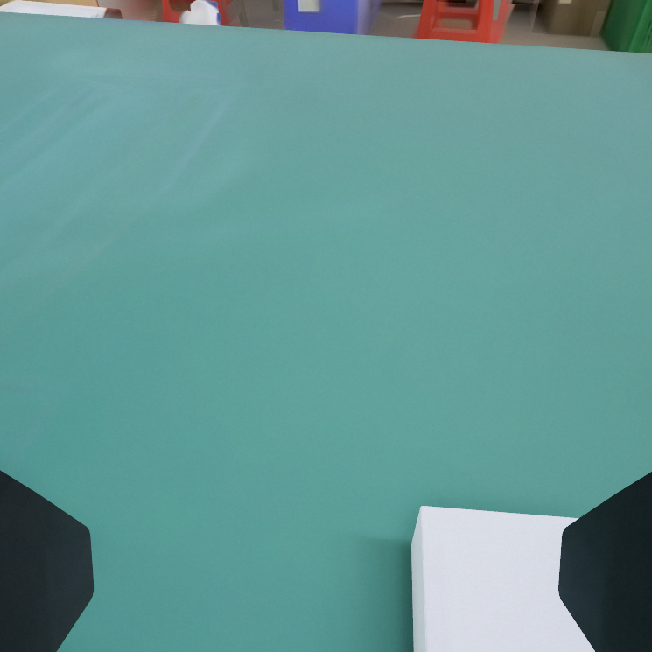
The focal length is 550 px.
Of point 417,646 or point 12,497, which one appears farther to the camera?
point 417,646

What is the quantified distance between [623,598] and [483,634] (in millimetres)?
101

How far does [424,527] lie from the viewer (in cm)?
17.7

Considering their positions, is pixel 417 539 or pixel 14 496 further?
pixel 417 539

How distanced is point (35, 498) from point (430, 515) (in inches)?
5.40

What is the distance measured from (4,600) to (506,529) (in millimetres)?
152

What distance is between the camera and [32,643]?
69 millimetres

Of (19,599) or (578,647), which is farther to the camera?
(578,647)

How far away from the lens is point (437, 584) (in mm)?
164

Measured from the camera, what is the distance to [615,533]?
7.0cm

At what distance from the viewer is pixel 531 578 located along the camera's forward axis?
0.165 meters

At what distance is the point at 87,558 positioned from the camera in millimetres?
85

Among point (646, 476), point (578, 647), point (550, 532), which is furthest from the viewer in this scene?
point (550, 532)

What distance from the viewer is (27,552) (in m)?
0.068

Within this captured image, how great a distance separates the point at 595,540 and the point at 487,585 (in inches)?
3.99

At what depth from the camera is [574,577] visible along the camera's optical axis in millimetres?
82

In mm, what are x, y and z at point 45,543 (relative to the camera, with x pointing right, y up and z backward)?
(-37, -29, -72)

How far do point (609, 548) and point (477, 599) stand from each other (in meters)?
0.103

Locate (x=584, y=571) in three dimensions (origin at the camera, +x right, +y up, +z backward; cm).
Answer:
(3.7, -3.6, -7.9)

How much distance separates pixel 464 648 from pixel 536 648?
0.065ft

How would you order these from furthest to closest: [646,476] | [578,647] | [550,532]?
[550,532] > [578,647] > [646,476]

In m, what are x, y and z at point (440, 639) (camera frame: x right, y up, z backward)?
(0.032, -0.088, -0.153)

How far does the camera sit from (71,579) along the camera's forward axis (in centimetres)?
8.0
